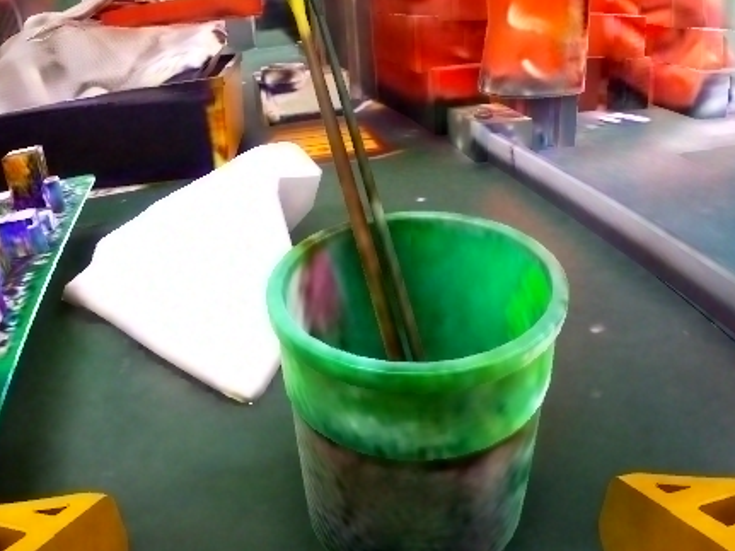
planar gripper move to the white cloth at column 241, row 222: 1.9 in to the left and 0.6 in up.
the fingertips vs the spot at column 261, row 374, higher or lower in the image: Lower.
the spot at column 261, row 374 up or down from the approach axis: Down.
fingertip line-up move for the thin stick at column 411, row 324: 0.4 in to the right and 0.8 in up.
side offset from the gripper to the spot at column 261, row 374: 1.3 in to the left.
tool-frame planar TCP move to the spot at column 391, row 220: 0.3 in to the right and 1.6 in up.
